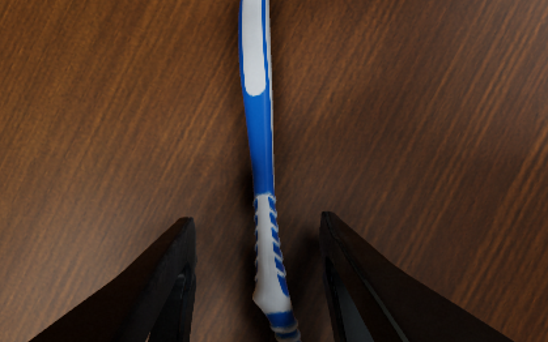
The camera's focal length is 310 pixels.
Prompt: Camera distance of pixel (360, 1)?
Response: I'd estimate 0.104 m.

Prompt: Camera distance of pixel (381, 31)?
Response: I'd estimate 0.104 m.

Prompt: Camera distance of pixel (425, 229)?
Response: I'd estimate 0.107 m.

